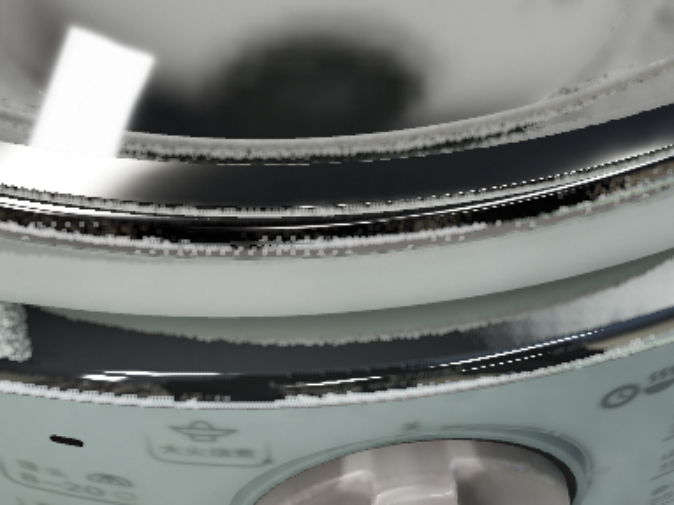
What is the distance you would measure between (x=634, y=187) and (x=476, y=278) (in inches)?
0.74

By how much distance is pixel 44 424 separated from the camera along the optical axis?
176 millimetres

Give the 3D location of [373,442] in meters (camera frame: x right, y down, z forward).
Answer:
(0.004, 0.021, 0.174)

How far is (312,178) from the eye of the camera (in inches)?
5.80

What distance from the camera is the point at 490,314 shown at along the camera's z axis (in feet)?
0.541

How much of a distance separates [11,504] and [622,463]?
75 millimetres

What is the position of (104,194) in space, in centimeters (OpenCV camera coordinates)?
(-2.1, -0.5, 14.8)

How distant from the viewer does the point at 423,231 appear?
153 mm

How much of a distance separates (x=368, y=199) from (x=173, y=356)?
3.0 centimetres

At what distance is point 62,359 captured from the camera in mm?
166

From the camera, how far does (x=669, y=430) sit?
0.191m

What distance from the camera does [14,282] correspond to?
0.164 m

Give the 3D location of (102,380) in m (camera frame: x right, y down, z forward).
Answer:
(-0.024, 0.013, 0.165)

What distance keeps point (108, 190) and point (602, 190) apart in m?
0.047

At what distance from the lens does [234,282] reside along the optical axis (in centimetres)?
15.9

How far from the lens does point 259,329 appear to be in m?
0.165

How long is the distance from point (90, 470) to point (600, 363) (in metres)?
0.060
